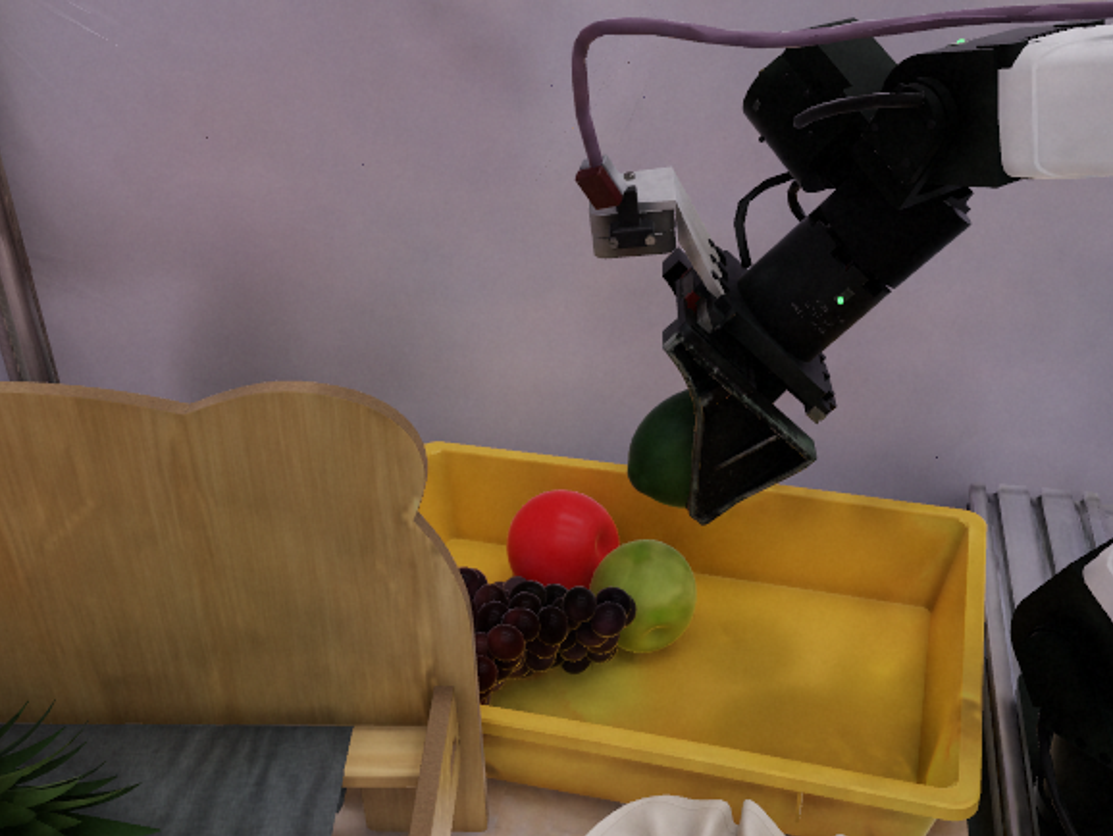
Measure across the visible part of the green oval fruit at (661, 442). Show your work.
Physical span ≈ 5.5 cm
Edge pixels: (656, 500), (665, 399)
Span in the image = √((665 - 656)² + (500 - 399)²) = 101 px
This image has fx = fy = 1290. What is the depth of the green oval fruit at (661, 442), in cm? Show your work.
Depth = focal length × physical span / span in the image = 1290 × 5.5 / 101 = 70.2 cm
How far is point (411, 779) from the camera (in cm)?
60.4
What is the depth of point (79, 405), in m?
0.542
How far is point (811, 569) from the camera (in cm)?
83.7
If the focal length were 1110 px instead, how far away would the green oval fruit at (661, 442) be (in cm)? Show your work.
Depth = focal length × physical span / span in the image = 1110 × 5.5 / 101 = 60.4 cm
